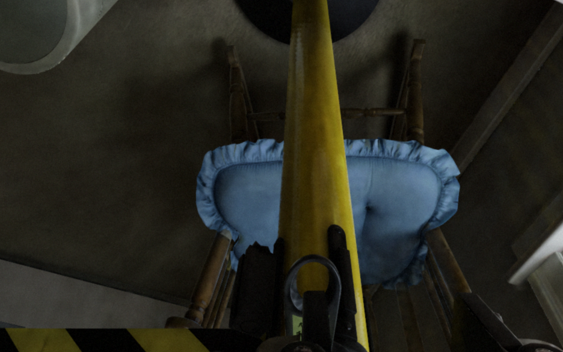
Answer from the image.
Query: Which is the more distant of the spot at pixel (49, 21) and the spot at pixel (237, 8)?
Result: The spot at pixel (237, 8)
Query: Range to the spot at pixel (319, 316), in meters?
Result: 0.142 m
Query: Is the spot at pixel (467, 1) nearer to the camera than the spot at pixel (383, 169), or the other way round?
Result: The spot at pixel (383, 169)
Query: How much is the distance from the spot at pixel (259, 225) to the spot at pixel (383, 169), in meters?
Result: 0.263 m
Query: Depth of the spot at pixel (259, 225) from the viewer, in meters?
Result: 0.981 m
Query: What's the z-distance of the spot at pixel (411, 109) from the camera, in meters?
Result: 1.047 m
